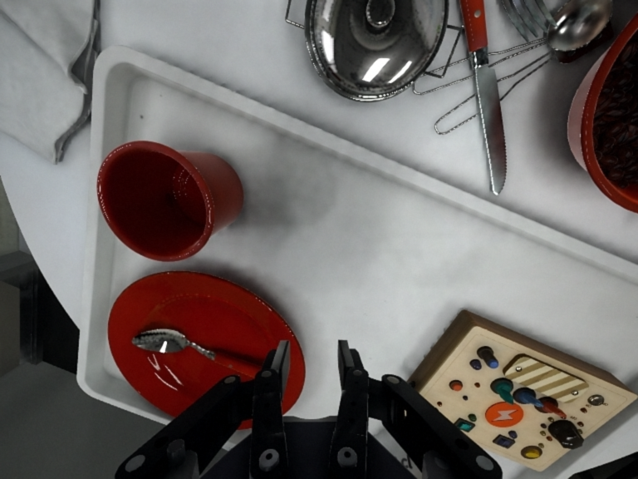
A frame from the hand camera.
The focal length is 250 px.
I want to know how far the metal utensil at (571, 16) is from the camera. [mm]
185 mm
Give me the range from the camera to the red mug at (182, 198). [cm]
26.2 cm
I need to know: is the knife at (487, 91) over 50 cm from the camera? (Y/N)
N
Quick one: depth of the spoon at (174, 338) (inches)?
12.9 in
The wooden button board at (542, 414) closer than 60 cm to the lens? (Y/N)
Y
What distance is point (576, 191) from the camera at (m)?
0.231 m
